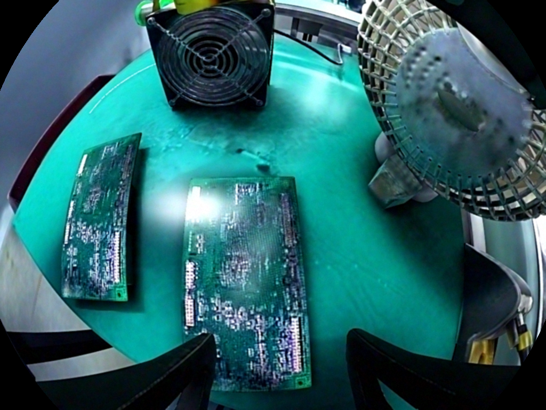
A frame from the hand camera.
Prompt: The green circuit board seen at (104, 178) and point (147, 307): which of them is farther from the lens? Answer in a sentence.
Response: The green circuit board seen at (104, 178), it's more distant.

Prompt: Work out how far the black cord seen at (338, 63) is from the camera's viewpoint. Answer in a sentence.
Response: I'd say 0.174 meters.

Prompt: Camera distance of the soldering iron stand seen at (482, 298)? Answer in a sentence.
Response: I'd say 0.110 meters.

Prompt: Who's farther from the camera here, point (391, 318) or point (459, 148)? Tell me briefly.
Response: Point (391, 318), by depth.

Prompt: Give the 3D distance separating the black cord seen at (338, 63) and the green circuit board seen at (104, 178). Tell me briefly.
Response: About 0.266 meters apart.

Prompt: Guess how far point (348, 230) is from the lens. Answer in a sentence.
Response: The camera is 0.170 meters from point (348, 230).

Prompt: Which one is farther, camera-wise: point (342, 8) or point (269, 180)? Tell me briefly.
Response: Point (342, 8), by depth.

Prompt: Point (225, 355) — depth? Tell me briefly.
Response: About 0.107 meters from the camera.

